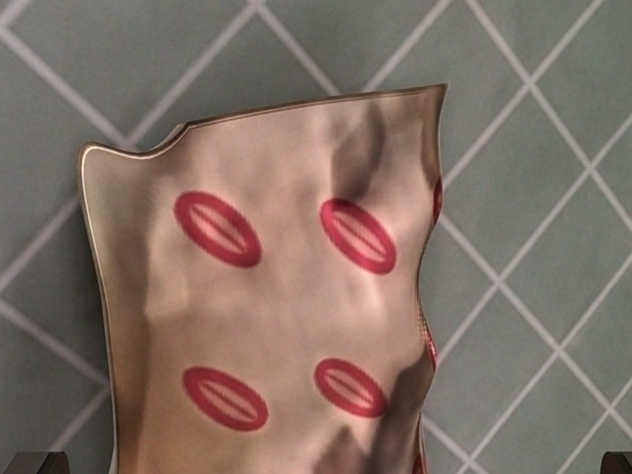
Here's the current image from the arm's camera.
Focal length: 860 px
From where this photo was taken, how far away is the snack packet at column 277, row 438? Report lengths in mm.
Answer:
about 200 mm
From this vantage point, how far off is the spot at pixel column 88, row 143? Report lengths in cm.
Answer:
about 16.7 cm
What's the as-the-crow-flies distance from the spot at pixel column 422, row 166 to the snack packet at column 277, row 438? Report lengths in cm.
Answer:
about 7.2 cm
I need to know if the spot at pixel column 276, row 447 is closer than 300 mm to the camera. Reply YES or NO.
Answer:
YES
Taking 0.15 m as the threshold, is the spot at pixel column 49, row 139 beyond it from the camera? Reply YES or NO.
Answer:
YES
